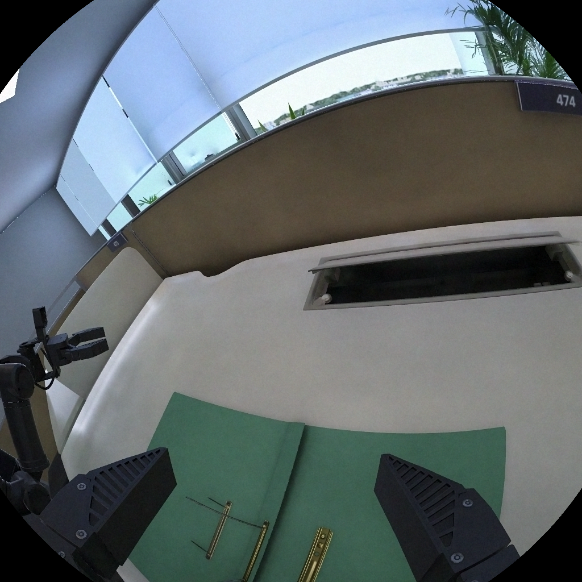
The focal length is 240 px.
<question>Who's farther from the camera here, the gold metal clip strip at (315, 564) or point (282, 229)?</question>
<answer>Point (282, 229)</answer>
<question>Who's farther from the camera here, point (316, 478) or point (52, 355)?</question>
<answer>Point (52, 355)</answer>
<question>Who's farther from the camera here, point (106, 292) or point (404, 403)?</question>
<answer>Point (106, 292)</answer>
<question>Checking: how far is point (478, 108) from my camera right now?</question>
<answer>23 cm</answer>
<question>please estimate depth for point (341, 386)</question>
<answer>28 cm</answer>
